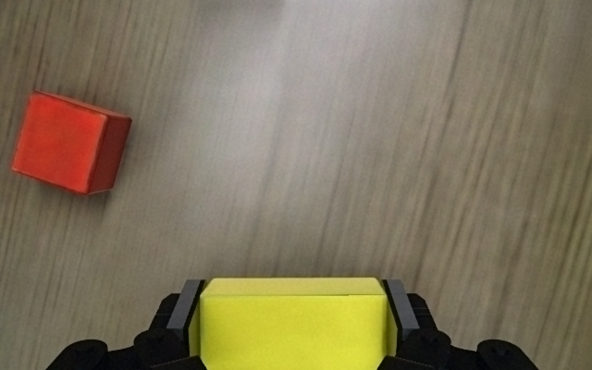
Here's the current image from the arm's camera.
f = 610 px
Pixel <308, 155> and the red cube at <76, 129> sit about 8.8 cm from each other.
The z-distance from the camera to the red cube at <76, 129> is 21.5 cm.
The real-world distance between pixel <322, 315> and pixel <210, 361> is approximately 3.9 cm.
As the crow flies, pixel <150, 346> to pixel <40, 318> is 10.6 cm.
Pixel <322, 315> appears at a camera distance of 19.9 cm.
